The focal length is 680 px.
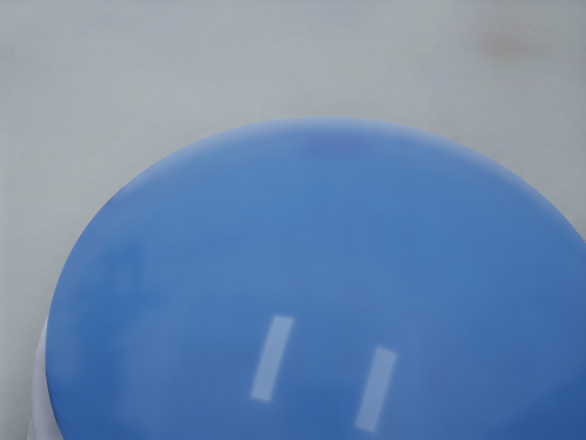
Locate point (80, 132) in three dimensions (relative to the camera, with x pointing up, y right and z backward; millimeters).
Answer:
(20, -50, -159)

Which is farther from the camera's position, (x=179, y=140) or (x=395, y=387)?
(x=179, y=140)

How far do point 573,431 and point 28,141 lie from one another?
131 millimetres

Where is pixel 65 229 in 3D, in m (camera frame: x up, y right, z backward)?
(-0.002, -0.046, -0.138)

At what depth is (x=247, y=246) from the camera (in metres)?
0.078

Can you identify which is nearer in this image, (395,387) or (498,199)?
(395,387)

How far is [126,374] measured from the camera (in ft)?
0.235

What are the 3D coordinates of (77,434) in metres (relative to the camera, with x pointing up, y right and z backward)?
(-0.022, -0.023, -0.071)

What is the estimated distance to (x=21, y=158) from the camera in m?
0.152

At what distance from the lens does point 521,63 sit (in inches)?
7.02

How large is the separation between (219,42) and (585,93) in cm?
9.6

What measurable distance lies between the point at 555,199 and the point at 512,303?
0.253 feet

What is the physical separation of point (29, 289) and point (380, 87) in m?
0.096

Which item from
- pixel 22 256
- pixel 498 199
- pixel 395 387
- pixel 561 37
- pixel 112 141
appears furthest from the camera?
pixel 561 37

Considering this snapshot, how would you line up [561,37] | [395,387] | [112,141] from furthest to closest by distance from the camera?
[561,37], [112,141], [395,387]

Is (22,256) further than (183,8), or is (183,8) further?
(183,8)

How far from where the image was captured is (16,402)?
0.112 meters

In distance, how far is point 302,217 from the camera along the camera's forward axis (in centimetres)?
8.0

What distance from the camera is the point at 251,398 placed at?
67 millimetres

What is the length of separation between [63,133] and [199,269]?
96 mm

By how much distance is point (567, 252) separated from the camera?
0.279 ft

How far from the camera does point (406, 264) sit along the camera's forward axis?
0.248 feet

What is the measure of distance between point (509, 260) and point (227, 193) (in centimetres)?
3.5
